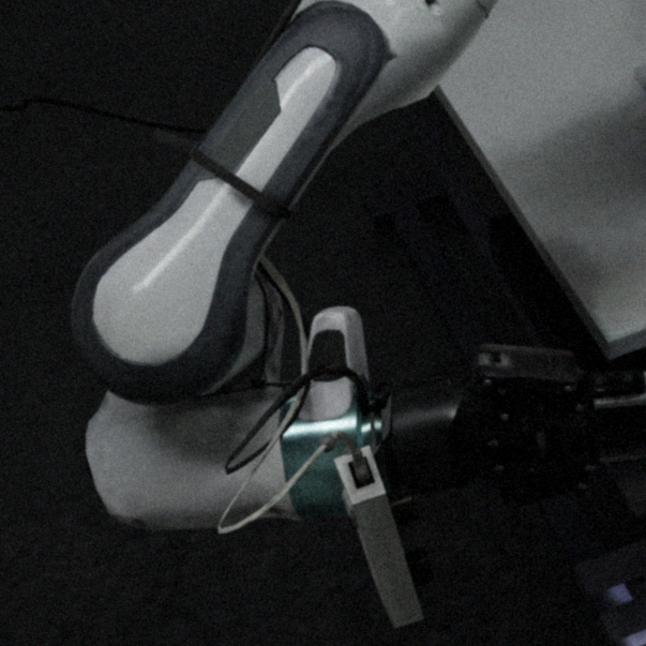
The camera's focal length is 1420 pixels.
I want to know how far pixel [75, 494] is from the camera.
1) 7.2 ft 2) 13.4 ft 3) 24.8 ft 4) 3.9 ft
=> 1) 7.2 ft
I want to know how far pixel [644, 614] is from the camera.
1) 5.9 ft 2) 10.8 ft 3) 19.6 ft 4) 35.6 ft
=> 1) 5.9 ft
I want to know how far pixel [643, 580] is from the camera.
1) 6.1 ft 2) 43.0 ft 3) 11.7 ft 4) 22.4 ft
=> 1) 6.1 ft
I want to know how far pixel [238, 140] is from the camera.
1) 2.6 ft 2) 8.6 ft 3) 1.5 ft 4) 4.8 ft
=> 1) 2.6 ft
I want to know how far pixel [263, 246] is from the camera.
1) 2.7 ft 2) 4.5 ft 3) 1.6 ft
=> 1) 2.7 ft
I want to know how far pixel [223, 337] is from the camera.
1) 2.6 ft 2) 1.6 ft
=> 1) 2.6 ft
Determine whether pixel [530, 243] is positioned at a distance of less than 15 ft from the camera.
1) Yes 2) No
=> 1) Yes
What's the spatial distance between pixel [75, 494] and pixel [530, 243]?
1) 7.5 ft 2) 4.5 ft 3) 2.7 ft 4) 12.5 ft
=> 3) 2.7 ft
